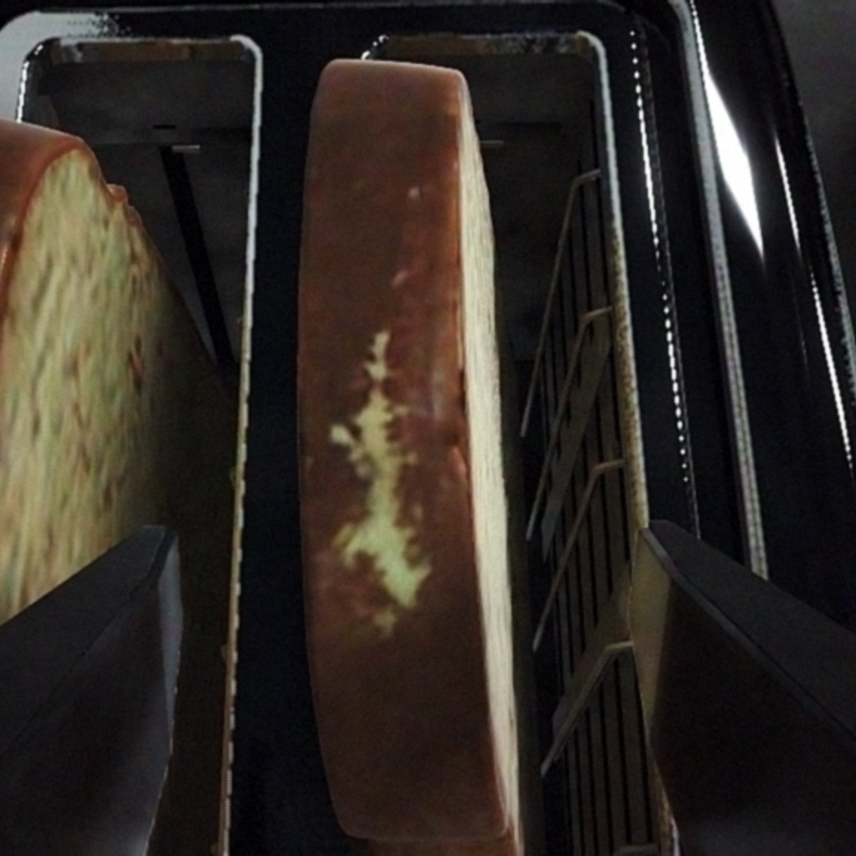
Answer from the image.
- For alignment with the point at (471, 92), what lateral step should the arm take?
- right 16 mm
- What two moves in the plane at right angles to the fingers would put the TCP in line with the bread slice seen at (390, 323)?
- left 1 mm, up 16 mm
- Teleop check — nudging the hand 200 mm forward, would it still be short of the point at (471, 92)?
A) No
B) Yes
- A)
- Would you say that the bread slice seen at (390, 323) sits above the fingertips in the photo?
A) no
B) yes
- B)
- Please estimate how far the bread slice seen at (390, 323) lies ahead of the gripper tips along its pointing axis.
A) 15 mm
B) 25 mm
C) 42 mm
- B)
